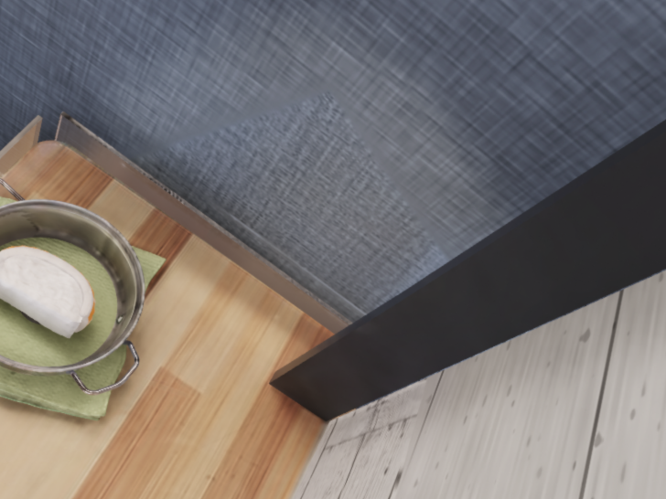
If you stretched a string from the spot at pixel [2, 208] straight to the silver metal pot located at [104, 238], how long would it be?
5.5 centimeters.
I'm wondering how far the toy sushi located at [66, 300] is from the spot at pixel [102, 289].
4.1 centimeters.
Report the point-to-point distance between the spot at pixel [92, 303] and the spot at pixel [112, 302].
3.4 centimeters.
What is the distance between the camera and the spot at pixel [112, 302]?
39.1 centimeters.
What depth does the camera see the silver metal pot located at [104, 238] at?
38.7 centimeters.
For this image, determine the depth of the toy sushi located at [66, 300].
35.1 centimeters.
